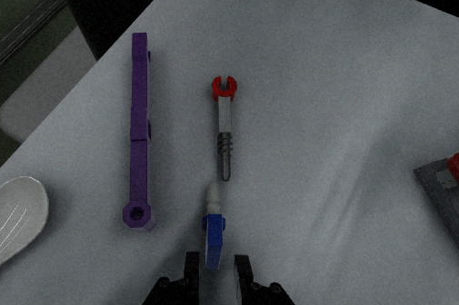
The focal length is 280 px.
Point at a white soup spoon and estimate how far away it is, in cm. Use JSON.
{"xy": [12, 228], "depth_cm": 20.5}
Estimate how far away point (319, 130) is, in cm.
23.3
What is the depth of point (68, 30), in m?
1.038
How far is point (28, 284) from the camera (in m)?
0.195
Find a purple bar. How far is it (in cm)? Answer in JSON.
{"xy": [134, 213], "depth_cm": 19.0}
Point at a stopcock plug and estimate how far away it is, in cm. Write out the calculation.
Position in the image: (213, 199)
Edge pixels: (213, 180), (213, 270)
Apparent span = 270 − 180 = 90 px
Real span ≈ 6.3 cm
Distance = focal length × real span ÷ apparent span = 280 × 6.3 ÷ 90 = 19.6 cm
